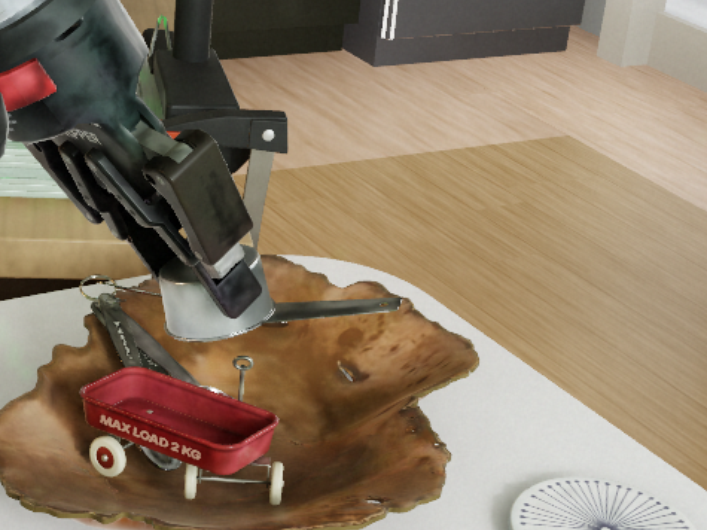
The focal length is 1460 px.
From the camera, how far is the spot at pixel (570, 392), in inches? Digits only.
96.2

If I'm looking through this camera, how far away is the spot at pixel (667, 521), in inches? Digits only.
31.2

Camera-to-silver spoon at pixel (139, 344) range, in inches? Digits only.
33.2

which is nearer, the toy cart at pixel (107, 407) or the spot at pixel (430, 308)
toy cart at pixel (107, 407)

